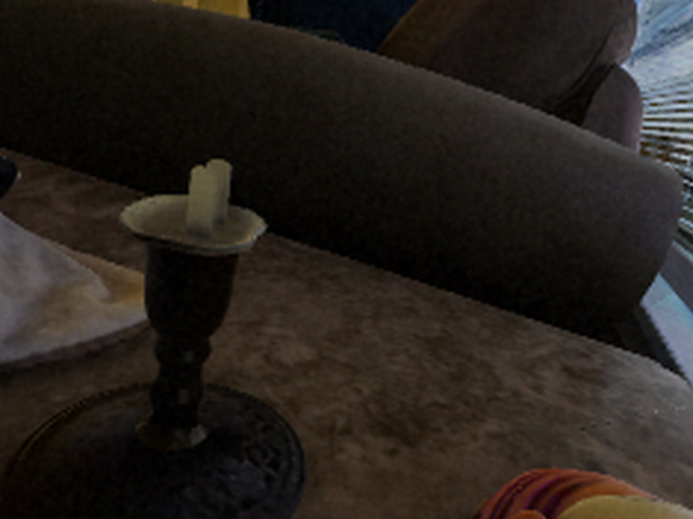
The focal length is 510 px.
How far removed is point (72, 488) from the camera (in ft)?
0.535

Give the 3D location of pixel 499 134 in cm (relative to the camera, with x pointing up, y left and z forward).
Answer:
(9.9, -12.6, 39.4)

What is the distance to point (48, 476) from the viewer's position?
0.552ft

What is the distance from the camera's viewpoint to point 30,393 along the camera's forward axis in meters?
0.211

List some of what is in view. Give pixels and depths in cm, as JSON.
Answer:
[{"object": "dark candlestick", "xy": [92, 514], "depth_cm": 15.7}]

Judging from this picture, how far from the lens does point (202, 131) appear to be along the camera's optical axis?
17.45 inches

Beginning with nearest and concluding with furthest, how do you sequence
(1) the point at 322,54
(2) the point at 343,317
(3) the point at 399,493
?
(3) the point at 399,493 → (2) the point at 343,317 → (1) the point at 322,54

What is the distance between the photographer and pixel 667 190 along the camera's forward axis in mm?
380

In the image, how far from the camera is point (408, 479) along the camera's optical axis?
0.199 meters

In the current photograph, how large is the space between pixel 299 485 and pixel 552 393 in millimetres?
166

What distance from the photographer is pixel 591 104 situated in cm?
46.8

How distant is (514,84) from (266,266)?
31.7cm

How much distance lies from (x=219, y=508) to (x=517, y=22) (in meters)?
0.477

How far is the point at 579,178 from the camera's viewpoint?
378 millimetres

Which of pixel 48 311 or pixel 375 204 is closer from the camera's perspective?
pixel 48 311

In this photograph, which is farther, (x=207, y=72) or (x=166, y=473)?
(x=207, y=72)

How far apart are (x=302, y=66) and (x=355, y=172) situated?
0.099m

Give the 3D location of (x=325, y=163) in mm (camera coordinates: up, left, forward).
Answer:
(75, 11, 411)
